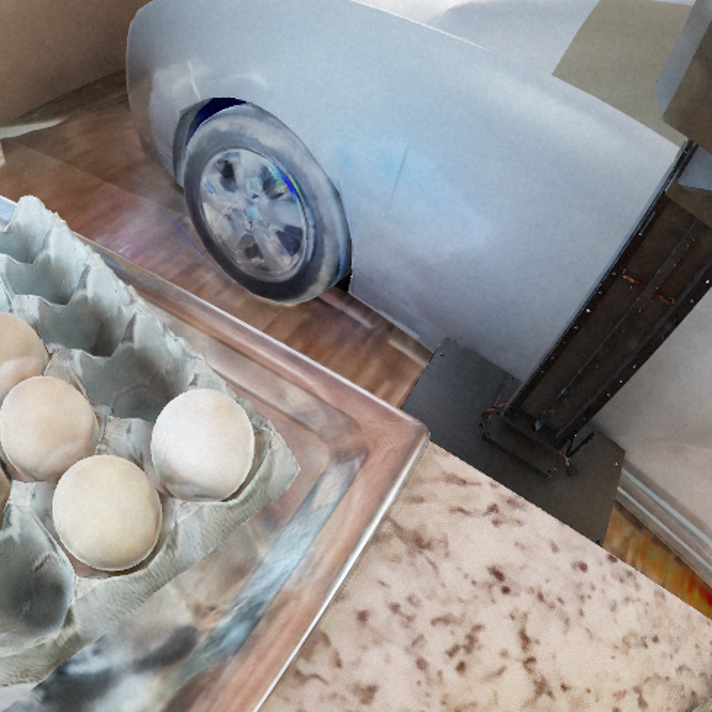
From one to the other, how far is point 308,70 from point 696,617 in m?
1.143

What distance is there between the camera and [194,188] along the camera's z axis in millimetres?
1499

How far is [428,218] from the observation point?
3.524 ft

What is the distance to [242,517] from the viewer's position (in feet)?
0.652

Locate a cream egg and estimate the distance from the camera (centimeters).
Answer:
[105,505], 15.7 centimeters

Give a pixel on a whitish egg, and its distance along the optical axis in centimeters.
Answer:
(206, 444), 18.3 centimeters

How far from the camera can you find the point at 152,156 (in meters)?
1.644

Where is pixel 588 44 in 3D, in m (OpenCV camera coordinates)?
(0.425, -0.569, 0.762)

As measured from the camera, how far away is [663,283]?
0.697m

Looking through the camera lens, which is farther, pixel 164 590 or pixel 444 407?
pixel 444 407

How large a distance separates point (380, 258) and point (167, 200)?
111.7cm

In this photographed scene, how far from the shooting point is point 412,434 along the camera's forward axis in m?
0.271

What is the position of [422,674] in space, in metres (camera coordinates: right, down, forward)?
(0.034, 0.144, 0.204)

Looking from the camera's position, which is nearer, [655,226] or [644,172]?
[655,226]

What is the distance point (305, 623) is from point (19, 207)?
301mm

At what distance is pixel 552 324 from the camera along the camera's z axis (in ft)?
3.380

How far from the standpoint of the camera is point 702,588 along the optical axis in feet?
4.410

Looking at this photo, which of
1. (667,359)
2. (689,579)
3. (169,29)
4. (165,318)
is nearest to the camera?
(165,318)

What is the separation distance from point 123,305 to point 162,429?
0.100 m
